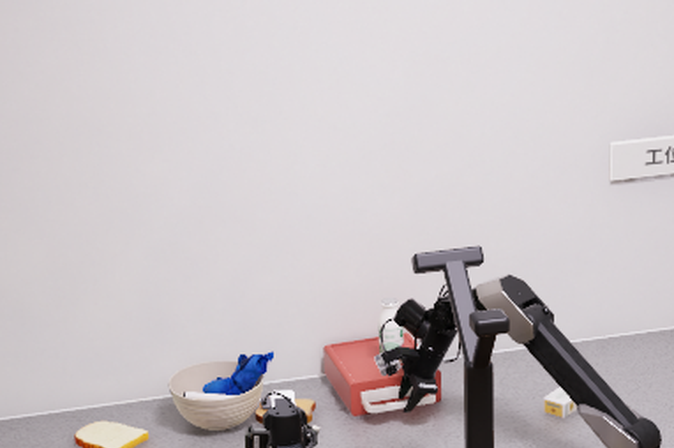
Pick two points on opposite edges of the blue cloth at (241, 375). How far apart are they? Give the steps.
Physical span ~ 13.8 cm
Edges: (219, 394), (269, 352)
Span in the image = sqrt((269 - 219)**2 + (394 - 352)**2) = 65 px
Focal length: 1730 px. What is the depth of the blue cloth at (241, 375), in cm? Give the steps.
Distance = focal length * physical span / span in the image = 1730 * 13.8 / 65 = 367.3 cm
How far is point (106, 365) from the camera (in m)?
3.617
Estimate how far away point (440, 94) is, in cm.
355.7
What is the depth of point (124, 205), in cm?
347.8
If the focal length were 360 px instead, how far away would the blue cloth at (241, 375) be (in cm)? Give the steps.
Distance = focal length * physical span / span in the image = 360 * 13.8 / 65 = 76.4 cm
